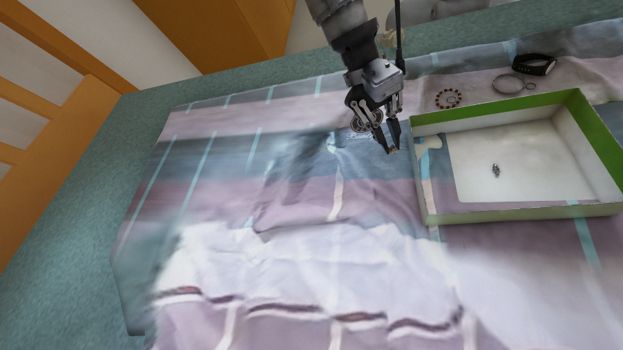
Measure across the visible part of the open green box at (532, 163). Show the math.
Real size ≈ 21.4 cm
Edges: (521, 96), (542, 219)
Size in pixels = √((542 − 521)² + (219 − 96)²) = 125 px
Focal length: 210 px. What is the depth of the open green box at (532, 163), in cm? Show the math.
Distance from the camera = focal length × real size ÷ size in pixels = 210 × 21.4 ÷ 125 = 36.0 cm
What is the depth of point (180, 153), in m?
0.641
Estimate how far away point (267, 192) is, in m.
0.496
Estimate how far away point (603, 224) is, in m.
0.316
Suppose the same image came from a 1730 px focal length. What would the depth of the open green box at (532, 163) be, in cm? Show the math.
Distance from the camera = focal length × real size ÷ size in pixels = 1730 × 21.4 ÷ 125 = 296.2 cm
